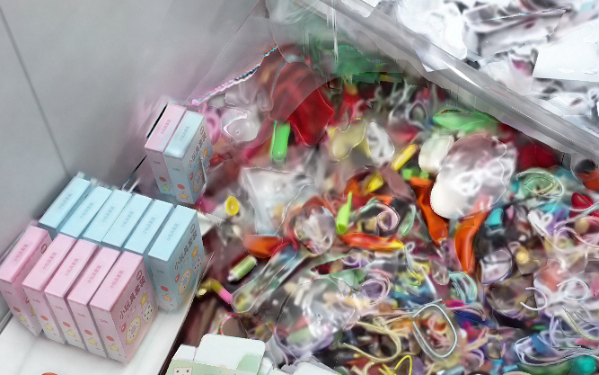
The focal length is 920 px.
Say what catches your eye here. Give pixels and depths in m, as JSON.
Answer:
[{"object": "light blue box", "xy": [112, 201], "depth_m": 0.911}]

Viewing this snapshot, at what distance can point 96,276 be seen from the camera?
2.800 feet

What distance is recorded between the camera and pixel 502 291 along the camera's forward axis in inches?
34.85

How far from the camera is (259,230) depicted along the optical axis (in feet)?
3.158

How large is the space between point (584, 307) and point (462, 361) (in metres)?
0.125

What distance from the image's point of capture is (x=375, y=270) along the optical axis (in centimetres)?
88.9

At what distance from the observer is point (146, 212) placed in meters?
0.899

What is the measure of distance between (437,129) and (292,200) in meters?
0.172

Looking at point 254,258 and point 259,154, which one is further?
point 259,154

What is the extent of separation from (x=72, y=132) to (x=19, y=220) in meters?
0.102

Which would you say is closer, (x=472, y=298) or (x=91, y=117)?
(x=472, y=298)

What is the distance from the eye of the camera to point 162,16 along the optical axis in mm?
1001

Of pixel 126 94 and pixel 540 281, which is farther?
pixel 126 94

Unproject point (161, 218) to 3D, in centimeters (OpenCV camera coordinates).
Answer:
(-13.4, 3.0, 89.4)

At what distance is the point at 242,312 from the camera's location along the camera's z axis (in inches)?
35.50

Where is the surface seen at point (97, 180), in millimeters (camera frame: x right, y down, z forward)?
(-218, -8, 994)

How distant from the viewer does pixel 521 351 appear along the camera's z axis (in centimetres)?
85.6

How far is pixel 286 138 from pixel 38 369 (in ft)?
1.182
